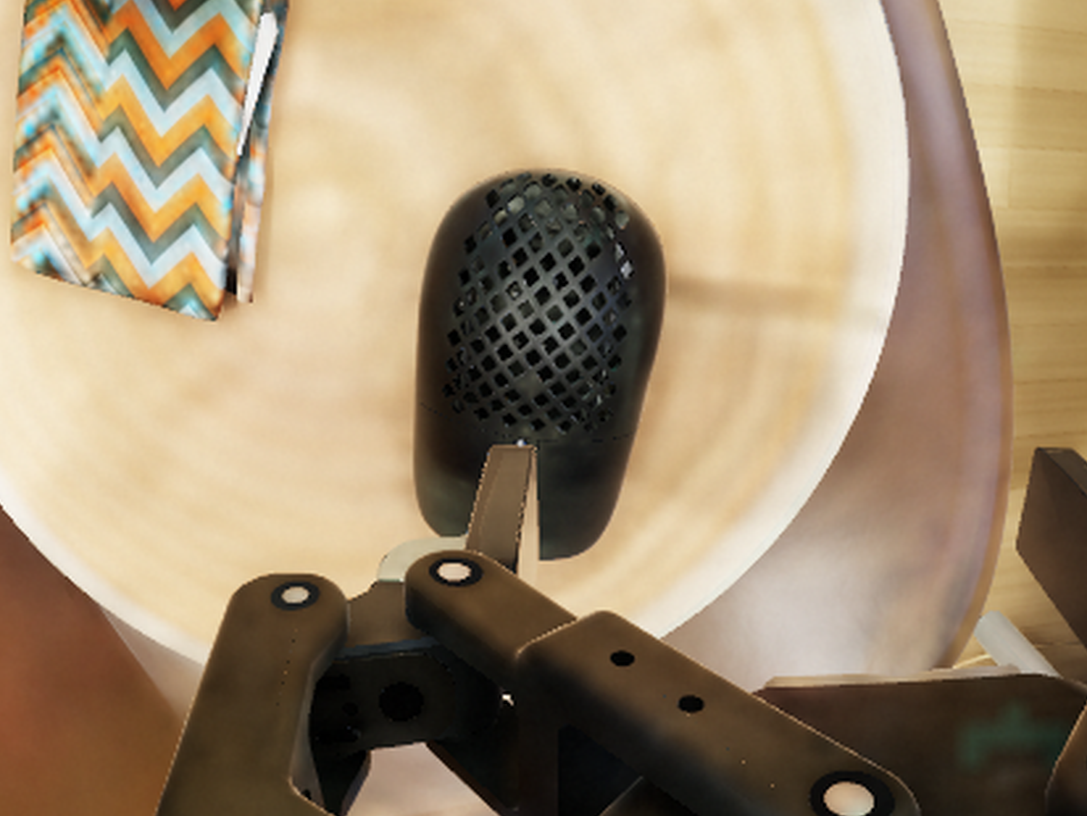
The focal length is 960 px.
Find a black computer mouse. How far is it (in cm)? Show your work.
Pixel: (525, 256)
Endpoints: (416, 332), (646, 386)
Span in pixels = √((646 − 416)² + (386 − 332)²) = 236 px
Physical span ≈ 6.3 cm
Depth = focal length × physical span / span in pixels = 960 × 6.3 / 236 = 25.6 cm
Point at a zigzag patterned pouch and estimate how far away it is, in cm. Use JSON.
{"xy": [188, 88], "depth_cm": 23.3}
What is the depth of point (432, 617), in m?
0.105
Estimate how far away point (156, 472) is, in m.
0.288
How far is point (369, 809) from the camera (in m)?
0.373
